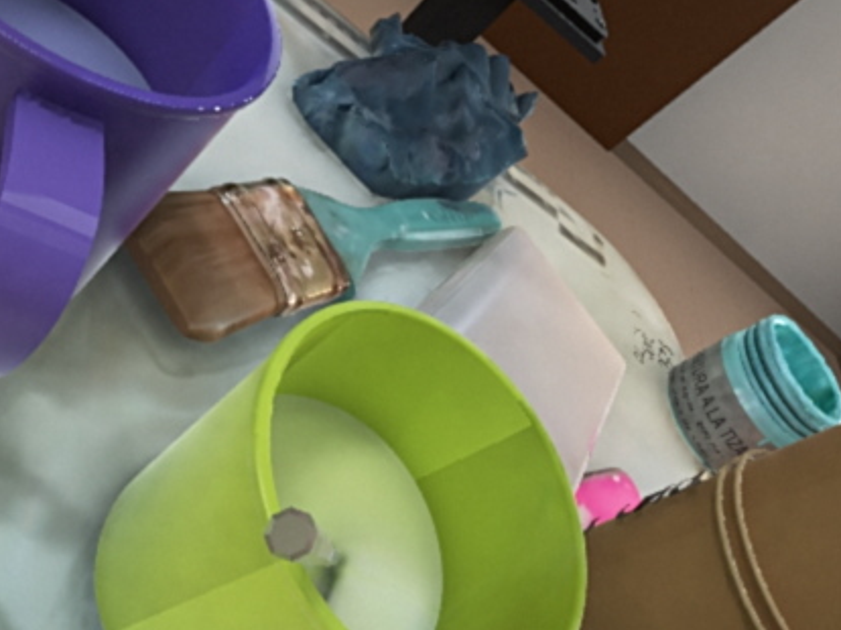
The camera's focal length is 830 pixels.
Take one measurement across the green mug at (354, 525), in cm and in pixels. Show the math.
Real size ~ 10.2 cm
Opposite edges: (136, 477), (586, 576)
Apparent size = sqrt((586 - 136)**2 + (576 - 477)**2) = 461 px
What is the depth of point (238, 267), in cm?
25.9
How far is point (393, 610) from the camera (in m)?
0.196
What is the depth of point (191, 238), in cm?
25.1
